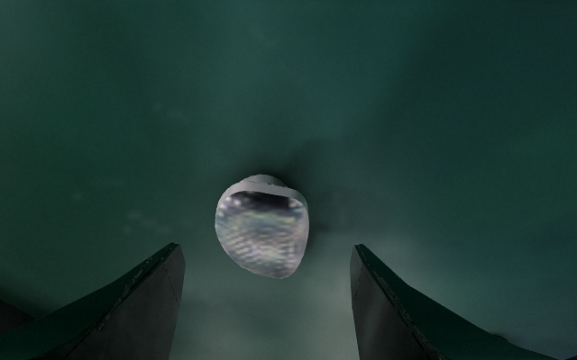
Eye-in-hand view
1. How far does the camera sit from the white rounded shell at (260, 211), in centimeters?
Looks like 13 cm.
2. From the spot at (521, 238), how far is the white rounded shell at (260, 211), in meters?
Close to 0.10 m.
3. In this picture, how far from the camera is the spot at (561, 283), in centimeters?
It's 20 cm away.
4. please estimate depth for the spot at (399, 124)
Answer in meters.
The depth is 0.14 m.
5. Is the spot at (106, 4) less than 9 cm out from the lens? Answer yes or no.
no
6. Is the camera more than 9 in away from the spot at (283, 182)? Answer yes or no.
no
